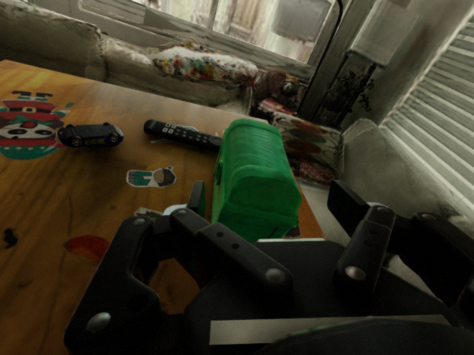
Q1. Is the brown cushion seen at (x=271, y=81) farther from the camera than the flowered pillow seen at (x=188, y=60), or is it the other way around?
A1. brown cushion

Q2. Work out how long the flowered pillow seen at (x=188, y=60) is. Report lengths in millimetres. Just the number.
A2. 657

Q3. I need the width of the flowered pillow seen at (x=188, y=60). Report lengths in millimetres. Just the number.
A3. 177

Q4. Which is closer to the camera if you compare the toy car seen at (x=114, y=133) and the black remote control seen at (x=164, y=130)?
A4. toy car

